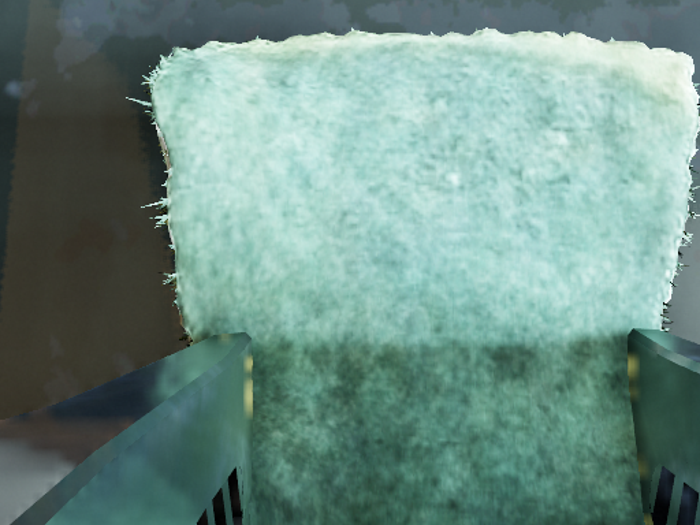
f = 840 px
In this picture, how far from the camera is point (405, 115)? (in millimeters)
Roughly 79 millimeters
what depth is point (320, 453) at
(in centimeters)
Roughly 8.1 centimeters
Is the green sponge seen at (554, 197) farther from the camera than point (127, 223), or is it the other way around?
Point (127, 223)
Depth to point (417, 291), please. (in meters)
Roughly 0.081 meters
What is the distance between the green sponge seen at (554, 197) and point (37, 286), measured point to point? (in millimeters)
Roughly 81 millimeters
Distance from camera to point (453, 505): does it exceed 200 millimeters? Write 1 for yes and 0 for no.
0
